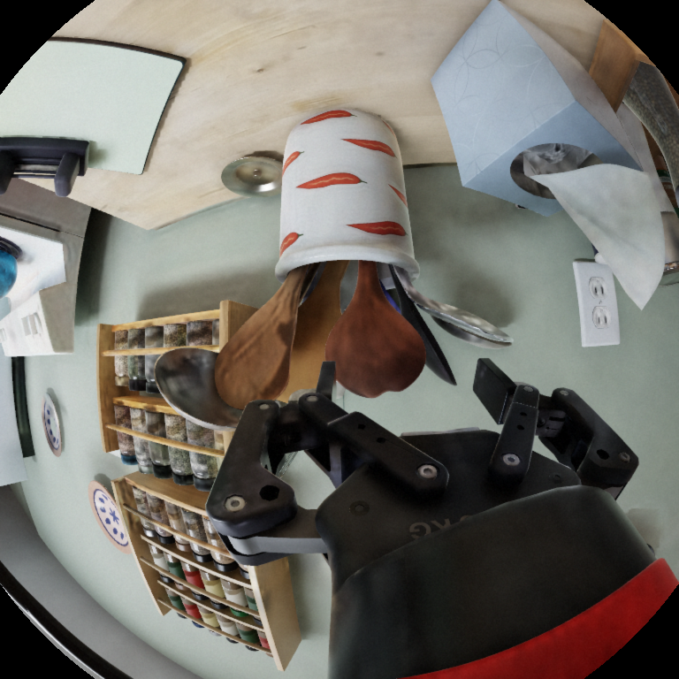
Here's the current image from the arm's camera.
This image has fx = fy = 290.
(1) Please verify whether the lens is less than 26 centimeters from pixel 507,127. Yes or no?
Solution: yes
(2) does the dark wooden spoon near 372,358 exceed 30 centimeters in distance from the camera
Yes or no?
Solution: no
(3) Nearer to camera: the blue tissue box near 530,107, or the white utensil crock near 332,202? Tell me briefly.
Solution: The blue tissue box, it seems.
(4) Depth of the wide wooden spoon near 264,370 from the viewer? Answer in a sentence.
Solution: I'd estimate 21.6 centimeters.
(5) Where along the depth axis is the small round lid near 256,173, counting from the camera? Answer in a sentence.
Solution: I'd estimate 32.9 centimeters.
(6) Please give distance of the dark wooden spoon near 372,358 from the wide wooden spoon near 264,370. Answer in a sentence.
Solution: I get 8.7 centimeters.
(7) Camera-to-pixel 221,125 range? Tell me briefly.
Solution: Roughly 23.9 centimeters from the viewpoint.
